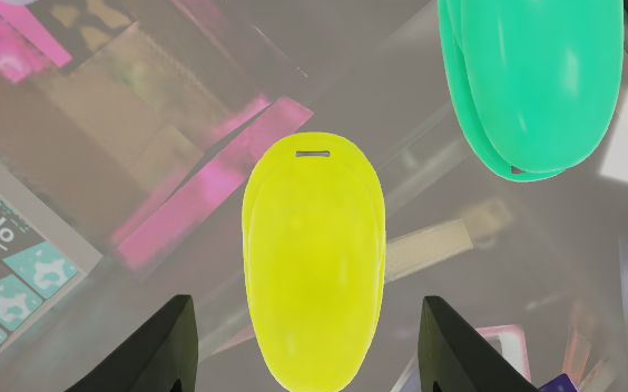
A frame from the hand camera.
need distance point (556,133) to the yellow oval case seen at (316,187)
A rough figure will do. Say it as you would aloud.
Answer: Four centimetres
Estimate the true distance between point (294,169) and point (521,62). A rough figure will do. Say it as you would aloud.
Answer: Four centimetres
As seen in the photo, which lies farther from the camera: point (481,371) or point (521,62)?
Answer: Point (521,62)
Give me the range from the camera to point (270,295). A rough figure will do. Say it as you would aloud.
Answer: Twelve centimetres
